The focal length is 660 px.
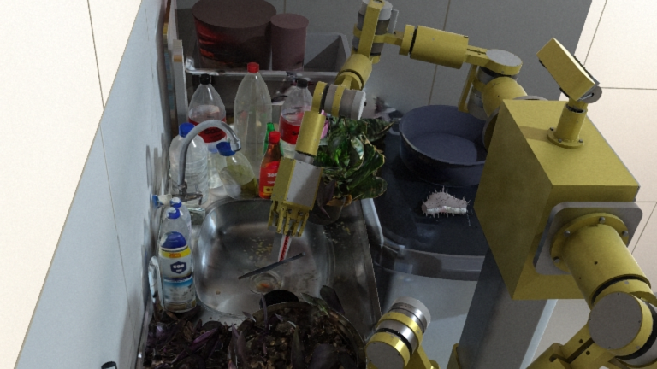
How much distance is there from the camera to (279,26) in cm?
178.7

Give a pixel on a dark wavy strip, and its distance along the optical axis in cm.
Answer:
(275, 264), 138.2 cm

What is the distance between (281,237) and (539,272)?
51.4 cm

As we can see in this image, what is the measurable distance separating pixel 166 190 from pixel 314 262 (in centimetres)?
45.3

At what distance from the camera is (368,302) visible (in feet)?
5.20

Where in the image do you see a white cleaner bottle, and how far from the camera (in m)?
[183, 284], 1.468 m

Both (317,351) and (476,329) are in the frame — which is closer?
(317,351)

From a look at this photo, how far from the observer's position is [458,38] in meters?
1.57

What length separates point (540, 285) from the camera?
129.9 cm

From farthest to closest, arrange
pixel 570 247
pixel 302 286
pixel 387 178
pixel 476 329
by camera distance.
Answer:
1. pixel 387 178
2. pixel 302 286
3. pixel 476 329
4. pixel 570 247

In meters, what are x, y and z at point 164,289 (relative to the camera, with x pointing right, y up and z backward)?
(-0.370, -0.238, -1.482)

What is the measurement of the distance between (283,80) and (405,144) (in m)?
0.45

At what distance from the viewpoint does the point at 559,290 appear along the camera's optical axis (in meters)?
1.31

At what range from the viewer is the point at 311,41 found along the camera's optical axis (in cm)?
207.0

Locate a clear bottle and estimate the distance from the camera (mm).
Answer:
(235, 174), 1779 mm

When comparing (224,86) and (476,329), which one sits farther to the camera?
(224,86)

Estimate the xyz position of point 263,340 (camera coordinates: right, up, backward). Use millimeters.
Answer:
(-127, -306, -1289)

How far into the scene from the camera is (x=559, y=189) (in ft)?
3.77

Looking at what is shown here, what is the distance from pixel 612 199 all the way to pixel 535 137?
18.3 centimetres

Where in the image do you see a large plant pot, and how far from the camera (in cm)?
(346, 329), 133.3 cm

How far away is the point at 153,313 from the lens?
4.966 ft
